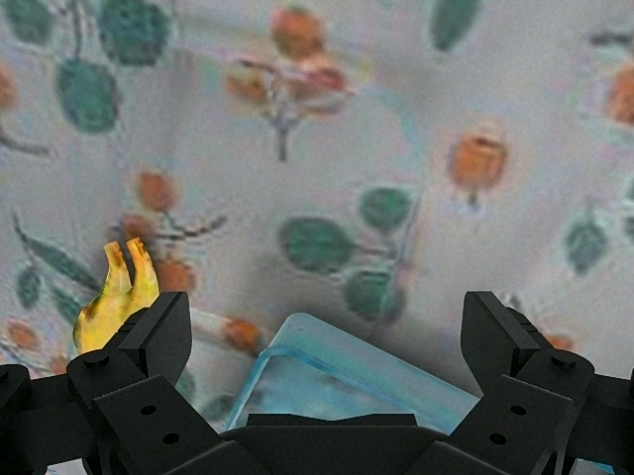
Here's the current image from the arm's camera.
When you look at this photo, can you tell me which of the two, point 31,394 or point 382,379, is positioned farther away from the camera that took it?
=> point 382,379
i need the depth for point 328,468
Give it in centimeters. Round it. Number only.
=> 7
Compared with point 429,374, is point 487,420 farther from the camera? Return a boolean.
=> False
